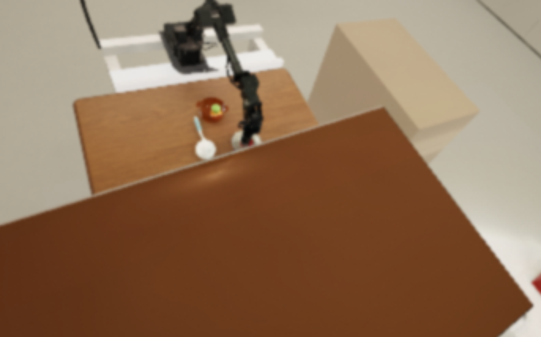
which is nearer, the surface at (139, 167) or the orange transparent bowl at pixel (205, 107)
surface at (139, 167)
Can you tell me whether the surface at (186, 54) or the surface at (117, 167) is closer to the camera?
surface at (117, 167)
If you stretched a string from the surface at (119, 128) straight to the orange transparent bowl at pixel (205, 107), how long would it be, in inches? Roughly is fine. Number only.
11
